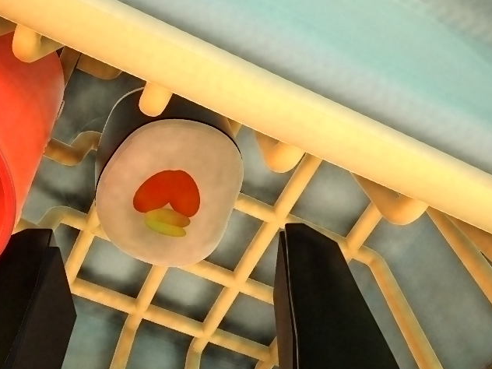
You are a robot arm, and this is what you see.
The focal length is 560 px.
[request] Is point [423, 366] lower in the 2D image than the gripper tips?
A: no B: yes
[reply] B
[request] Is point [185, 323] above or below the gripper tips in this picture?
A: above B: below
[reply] B
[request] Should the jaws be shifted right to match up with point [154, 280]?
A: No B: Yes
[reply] A
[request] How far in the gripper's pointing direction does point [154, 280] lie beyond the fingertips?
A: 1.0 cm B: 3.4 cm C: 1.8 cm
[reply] B
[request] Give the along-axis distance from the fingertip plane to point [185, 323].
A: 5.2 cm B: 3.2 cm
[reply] B
